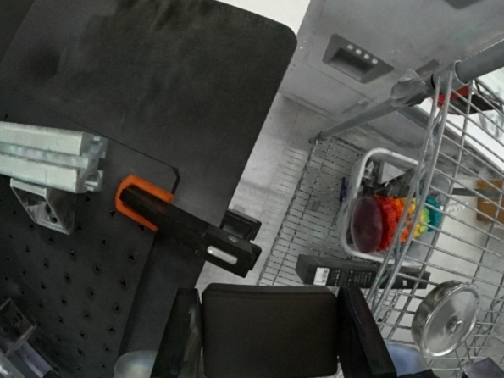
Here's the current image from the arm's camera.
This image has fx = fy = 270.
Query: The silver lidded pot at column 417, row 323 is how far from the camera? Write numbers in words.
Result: two hundred twenty-eight millimetres
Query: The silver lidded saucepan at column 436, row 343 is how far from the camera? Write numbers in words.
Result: two hundred thirteen millimetres
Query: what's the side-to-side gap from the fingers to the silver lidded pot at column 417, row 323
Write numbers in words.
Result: right one hundred seventy-four millimetres
